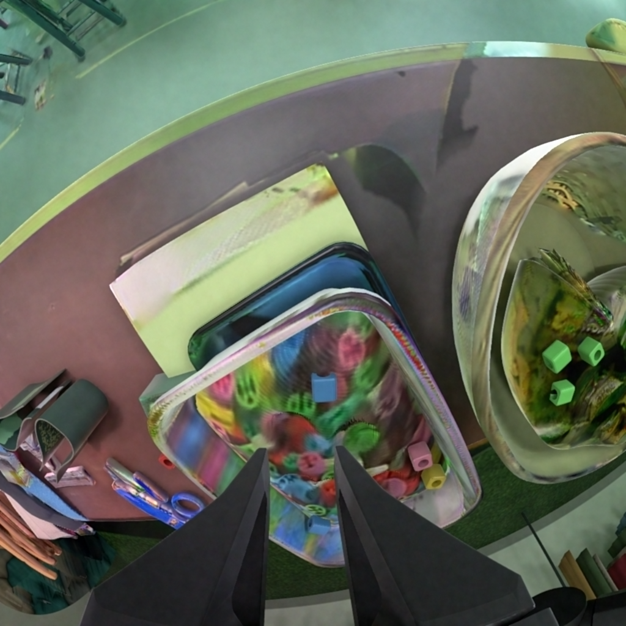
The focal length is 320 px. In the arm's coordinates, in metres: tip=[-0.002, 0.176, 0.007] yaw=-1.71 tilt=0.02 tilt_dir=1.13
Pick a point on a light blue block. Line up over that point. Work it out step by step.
Light blue block: pixel (320, 393)
Going straight down, the gripper lands at: (301, 392)
Offset right in the image ≈ 0.008 m
Offset up in the image ≈ 0.002 m
Image right, in the arm's axes = (cos(yaw), sin(yaw)) = (cos(-1.71), sin(-1.71)) = (-0.139, -0.990)
Image up, in the arm's axes = (-sin(yaw), cos(yaw)) = (0.990, -0.139)
Move = offset right × image right + offset up × image up = 0.008 × (-0.139, -0.990) + 0.002 × (0.990, -0.139) = (0.001, -0.008) m
Target = tip + move = (-0.002, 0.176) + (0.001, -0.008) = (-0.001, 0.168) m
Length of the move = √(0.001² + (-0.008)²) = 0.008 m
Lined up already (within 0.02 m)? 0.008 < 0.02, so yes
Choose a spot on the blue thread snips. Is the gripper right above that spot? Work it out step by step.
Blue thread snips: pixel (171, 513)
Going straight down, the gripper lands at: (301, 392)
Offset right in the image ≈ -0.126 m
Offset up in the image ≈ -0.171 m
Image right, in the arm's axes = (cos(yaw), sin(yaw)) = (cos(-1.71), sin(-1.71)) = (-0.139, -0.990)
Image up, in the arm's axes = (-sin(yaw), cos(yaw)) = (0.990, -0.139)
Move = offset right × image right + offset up × image up = -0.126 × (-0.139, -0.990) + (-0.171) × (0.990, -0.139) = (-0.152, 0.149) m
Target = tip + move = (-0.002, 0.176) + (-0.152, 0.149) = (-0.154, 0.325) m
Length of the move = √((-0.152)² + 0.149²) = 0.213 m
Lined up (within 0.02 m)? 0.213 ≥ 0.02, so no
